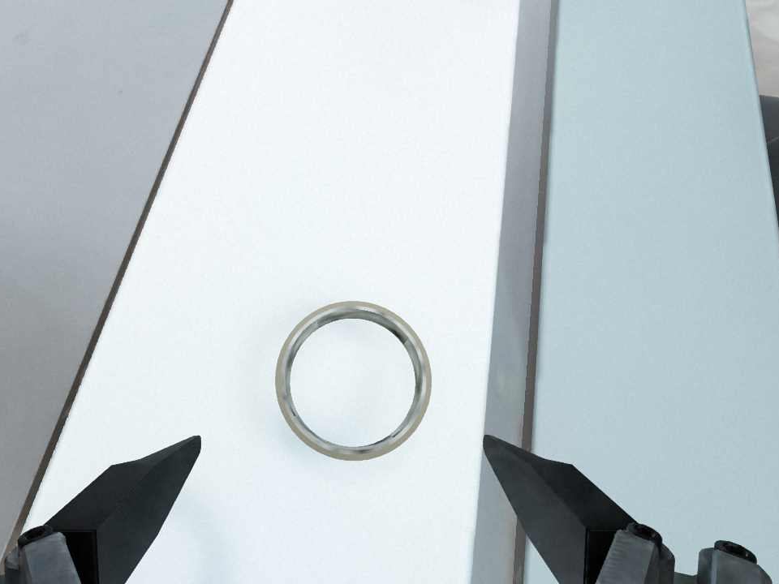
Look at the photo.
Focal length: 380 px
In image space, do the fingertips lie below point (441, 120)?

yes

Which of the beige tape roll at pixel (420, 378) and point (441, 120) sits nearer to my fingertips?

beige tape roll at pixel (420, 378)

